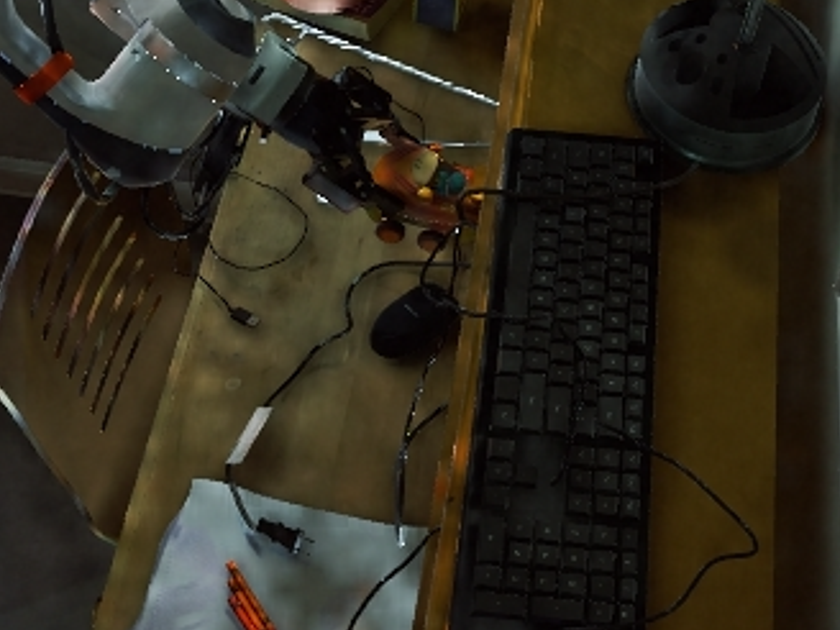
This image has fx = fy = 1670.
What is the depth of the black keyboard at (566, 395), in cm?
120.8
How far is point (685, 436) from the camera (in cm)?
121.3
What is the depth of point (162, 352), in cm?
209.0
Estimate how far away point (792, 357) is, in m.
1.480
